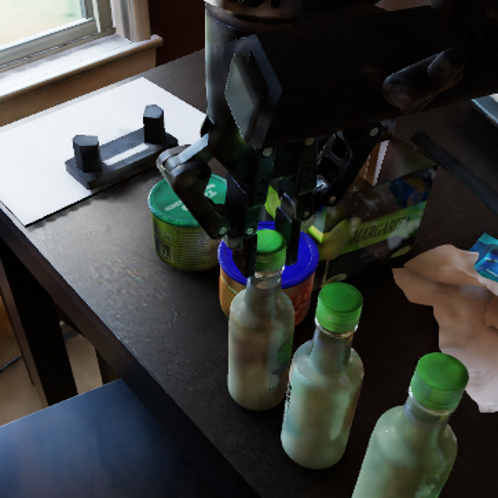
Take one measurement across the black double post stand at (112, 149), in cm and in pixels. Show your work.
Real size: about 13.2 cm
Opposite edges: (66, 171), (164, 125)
Size in the image = sqrt((164 - 66)^2 + (171 - 125)^2) = 108 px
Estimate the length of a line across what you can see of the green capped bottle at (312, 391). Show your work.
Real size: about 4.7 cm
Opposite edges: (287, 385), (357, 402)
Size in the image = sqrt((357 - 287)^2 + (402 - 385)^2) = 72 px
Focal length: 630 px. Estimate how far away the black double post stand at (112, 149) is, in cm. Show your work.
Distance from the camera = focal length * real size / size in the image = 630 * 13.2 / 108 = 77.0 cm
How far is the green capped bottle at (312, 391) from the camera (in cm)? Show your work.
Distance from the camera = focal length * real size / size in the image = 630 * 4.7 / 72 = 41.1 cm
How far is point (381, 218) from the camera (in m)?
0.564
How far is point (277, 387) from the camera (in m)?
0.486
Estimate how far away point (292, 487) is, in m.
0.458
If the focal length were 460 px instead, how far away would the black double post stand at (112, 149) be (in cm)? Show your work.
Distance from the camera = focal length * real size / size in the image = 460 * 13.2 / 108 = 56.2 cm
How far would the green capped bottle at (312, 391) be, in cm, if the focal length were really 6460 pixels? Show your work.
Distance from the camera = focal length * real size / size in the image = 6460 * 4.7 / 72 = 421.7 cm
